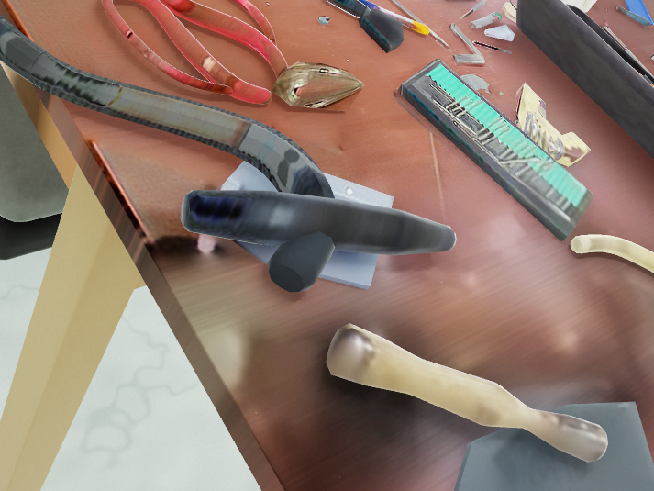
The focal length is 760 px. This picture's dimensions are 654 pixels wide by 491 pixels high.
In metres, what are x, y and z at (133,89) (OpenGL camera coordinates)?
(-0.099, 0.080, -0.391)

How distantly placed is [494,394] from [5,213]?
0.849m

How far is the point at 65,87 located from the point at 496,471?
283 millimetres

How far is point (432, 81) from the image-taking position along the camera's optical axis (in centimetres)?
54.5

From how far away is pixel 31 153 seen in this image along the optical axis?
3.424ft

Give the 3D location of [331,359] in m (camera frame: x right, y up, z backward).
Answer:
(0.002, -0.053, -0.357)

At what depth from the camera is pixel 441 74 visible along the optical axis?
556 mm

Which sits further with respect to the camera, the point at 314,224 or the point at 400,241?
the point at 400,241

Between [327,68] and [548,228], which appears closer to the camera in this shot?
[327,68]

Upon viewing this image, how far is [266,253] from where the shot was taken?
0.387 m

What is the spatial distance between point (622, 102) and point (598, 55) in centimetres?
5.0

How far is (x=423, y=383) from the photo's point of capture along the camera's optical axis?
360 mm

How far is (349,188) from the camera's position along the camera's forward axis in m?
0.444

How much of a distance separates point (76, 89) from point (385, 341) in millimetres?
198

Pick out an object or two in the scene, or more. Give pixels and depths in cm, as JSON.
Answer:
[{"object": "black tool handle", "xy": [266, 225], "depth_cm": 36.8}, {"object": "green bur holder tray", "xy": [523, 170], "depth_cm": 53.0}, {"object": "tool pouch", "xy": [622, 102], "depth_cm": 60.2}, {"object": "black brush", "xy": [384, 27], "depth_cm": 55.5}, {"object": "hose", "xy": [104, 98], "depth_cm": 38.4}]

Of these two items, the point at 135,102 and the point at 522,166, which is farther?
the point at 522,166

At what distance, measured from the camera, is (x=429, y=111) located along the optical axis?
1.708 feet

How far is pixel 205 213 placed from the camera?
1.167 ft
